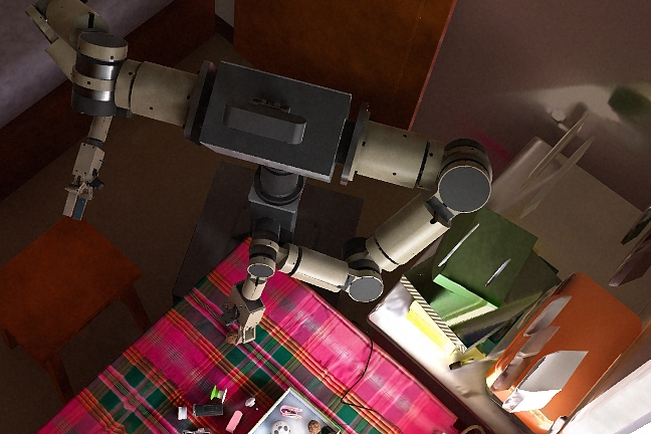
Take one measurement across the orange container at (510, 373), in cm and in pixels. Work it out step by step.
Physical span ≈ 9.7 cm
Opposite edges: (495, 392), (524, 357)
Span in the image = sqrt((524 - 495)^2 + (392 - 357)^2) = 45 px
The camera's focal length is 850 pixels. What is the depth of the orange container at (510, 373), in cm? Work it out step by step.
Depth = focal length * physical span / span in the image = 850 * 9.7 / 45 = 183.2 cm
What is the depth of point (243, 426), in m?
1.971
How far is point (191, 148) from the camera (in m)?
3.208
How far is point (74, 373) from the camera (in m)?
2.777
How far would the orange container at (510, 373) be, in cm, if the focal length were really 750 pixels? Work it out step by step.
Depth = focal length * physical span / span in the image = 750 * 9.7 / 45 = 161.7 cm
